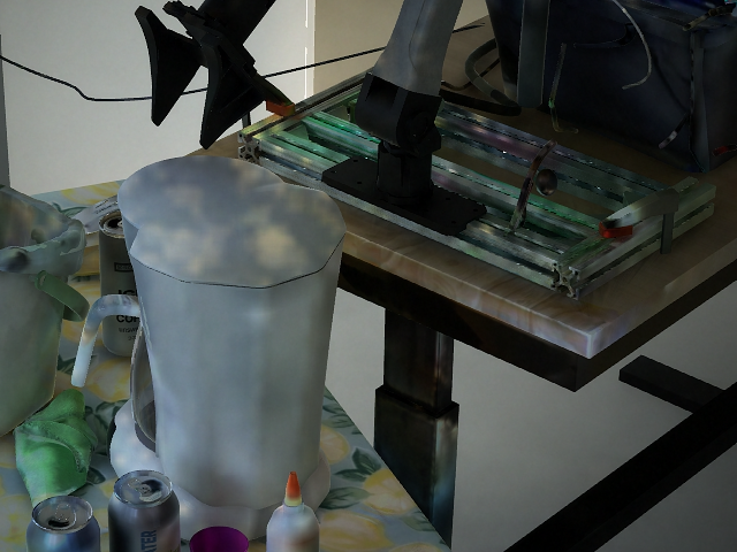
Q1. What's the distance between the pale green container at <19, 214> and the thick cord at <477, 104>? No need to be exact.
A1. roughly 0.7 m

Q2. What's the distance between the spot at pixel <103, 515> and the green cloth at <70, 443>? No need to be exact.
A2. roughly 0.1 m

Q3. What's the distance between the white glue bottle at <303, 523> and the spot at pixel <240, 538>? No need to be exact.
A3. roughly 0.1 m

